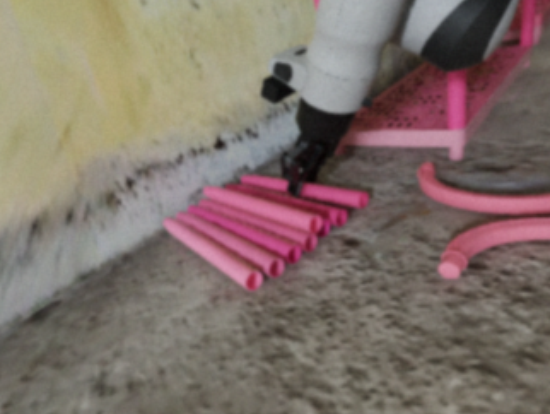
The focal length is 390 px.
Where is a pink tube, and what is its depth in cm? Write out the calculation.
Pixel: (339, 199)
Opposite edges: (302, 189), (368, 200)
Apparent size = √((368 − 302)² + (200 − 189)²) = 67 px
Real size ≈ 10.0 cm
Distance = focal length × real size ÷ apparent size = 390 × 10.0 ÷ 67 = 58.2 cm
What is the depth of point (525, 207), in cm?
45.3
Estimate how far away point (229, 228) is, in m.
0.567
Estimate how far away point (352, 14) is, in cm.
39.1
